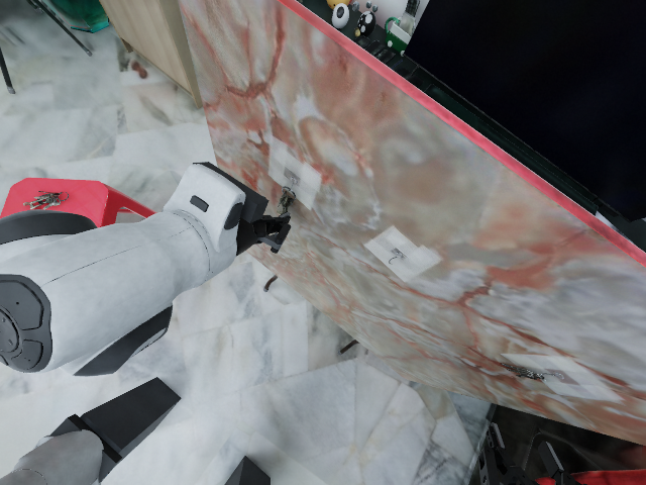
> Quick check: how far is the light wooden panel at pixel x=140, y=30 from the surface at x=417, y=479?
2540mm
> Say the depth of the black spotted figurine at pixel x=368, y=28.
1033mm
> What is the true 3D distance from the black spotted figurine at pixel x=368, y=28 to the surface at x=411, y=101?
1120mm
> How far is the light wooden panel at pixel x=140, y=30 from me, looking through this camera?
1219mm
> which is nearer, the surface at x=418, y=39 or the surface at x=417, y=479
the surface at x=418, y=39
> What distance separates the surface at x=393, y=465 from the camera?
1122mm
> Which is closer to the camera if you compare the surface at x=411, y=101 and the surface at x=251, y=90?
the surface at x=411, y=101
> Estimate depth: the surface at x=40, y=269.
147mm
